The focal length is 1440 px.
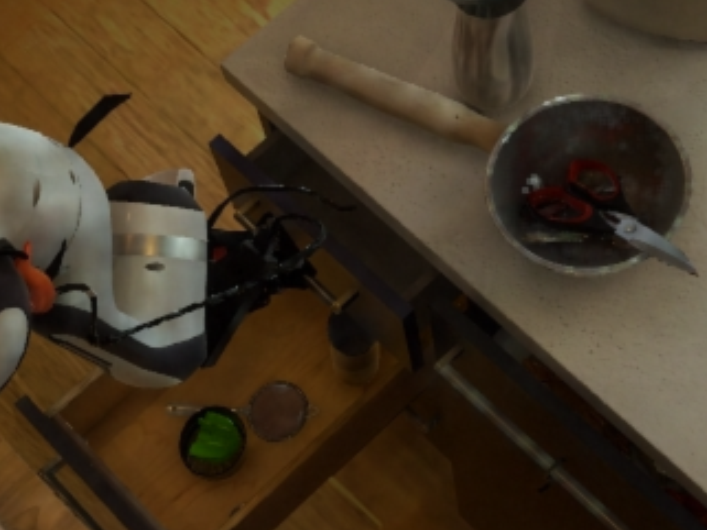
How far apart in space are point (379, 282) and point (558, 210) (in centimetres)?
20.0

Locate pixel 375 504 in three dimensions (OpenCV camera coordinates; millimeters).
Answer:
(36, 387, 2303)

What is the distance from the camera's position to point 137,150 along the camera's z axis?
2655 mm

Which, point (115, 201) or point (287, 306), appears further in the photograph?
point (287, 306)

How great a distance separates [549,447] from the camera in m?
1.511

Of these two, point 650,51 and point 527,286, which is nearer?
point 527,286

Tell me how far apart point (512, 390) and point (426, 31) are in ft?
1.347

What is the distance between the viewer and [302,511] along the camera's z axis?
231.1 cm

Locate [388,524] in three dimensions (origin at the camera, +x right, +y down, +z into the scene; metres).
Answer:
(0.056, 0.416, 2.285)

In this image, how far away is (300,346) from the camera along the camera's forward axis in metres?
1.775

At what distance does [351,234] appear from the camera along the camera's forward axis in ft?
5.461

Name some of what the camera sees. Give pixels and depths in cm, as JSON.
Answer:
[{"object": "metallic bowl", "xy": [545, 157], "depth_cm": 147.7}, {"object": "tall metallic container", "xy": [503, 49], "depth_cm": 144.0}, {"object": "wooden rolling pin", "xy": [426, 113], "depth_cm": 149.9}, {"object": "red handled utensil", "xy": [664, 249], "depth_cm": 134.2}]

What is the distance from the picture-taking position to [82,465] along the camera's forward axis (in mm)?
1619

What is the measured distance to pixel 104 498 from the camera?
1.599m

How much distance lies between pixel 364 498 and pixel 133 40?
3.362 feet

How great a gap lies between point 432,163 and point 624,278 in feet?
0.774

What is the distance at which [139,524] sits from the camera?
1580mm

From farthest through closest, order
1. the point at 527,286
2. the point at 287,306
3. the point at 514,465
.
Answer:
the point at 287,306
the point at 514,465
the point at 527,286
